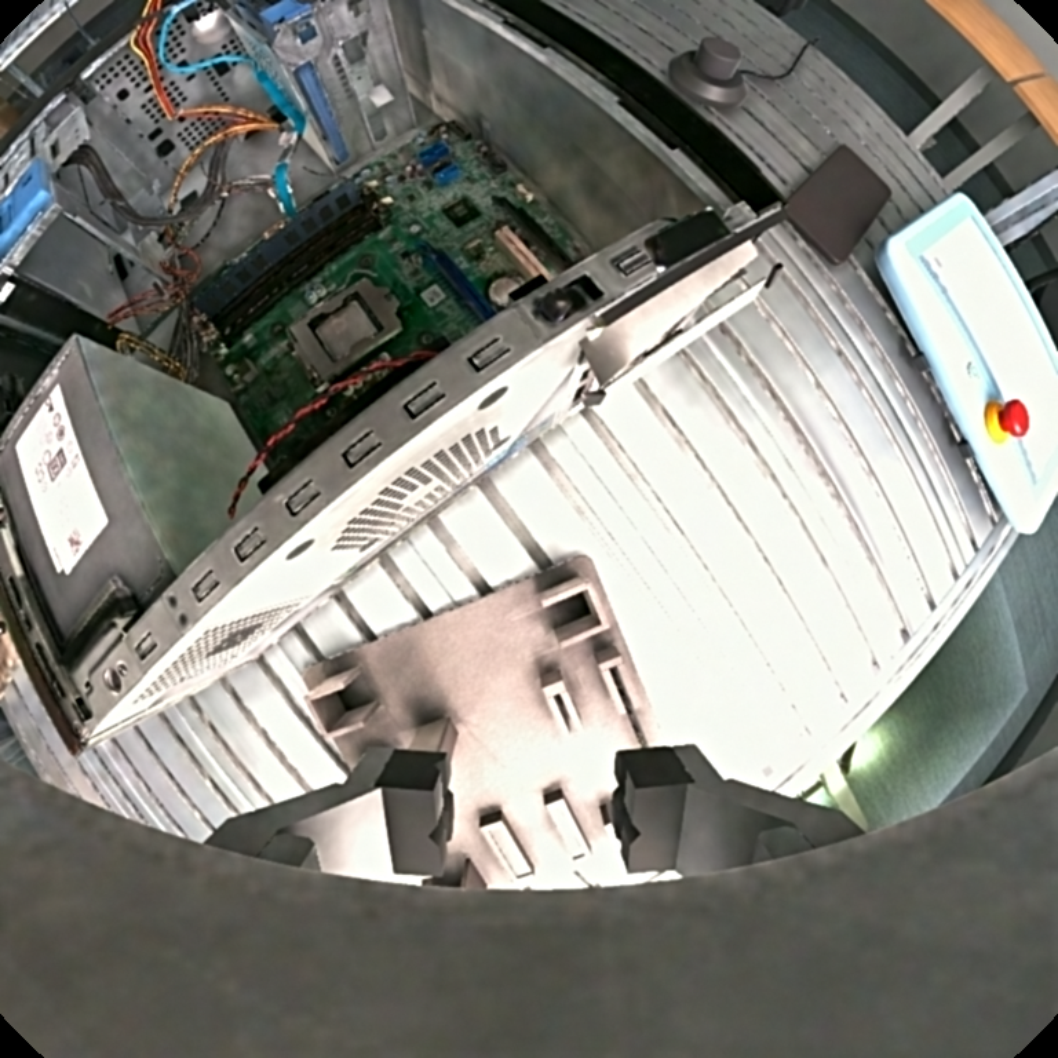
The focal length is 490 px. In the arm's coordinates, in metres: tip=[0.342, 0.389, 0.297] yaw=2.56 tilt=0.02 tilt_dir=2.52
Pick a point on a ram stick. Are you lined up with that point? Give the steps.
Ram stick: pixel (289, 239)
Spot straight below the gripper: (520, 602)
Error right in the image ≈ -0.154 m
Error up in the image ≈ 0.240 m
Image right, in the arm's axes = (cos(yaw), sin(yaw)) = (cos(2.56), sin(2.56)) = (-0.836, 0.549)
Image up, in the arm's axes = (-sin(yaw), cos(yaw)) = (-0.549, -0.836)
Move = error right · image right + error up · image up = -0.154 · (-0.836, 0.549) + 0.240 · (-0.549, -0.836) = (-0.003, -0.285) m
Goal = tip + move = (0.342, 0.389) + (-0.003, -0.285) = (0.339, 0.104) m
Distance to move = √((-0.003)² + (-0.285)²) = 0.285 m
Lined up (within 0.02 m)? 0.285 ≥ 0.02, so no
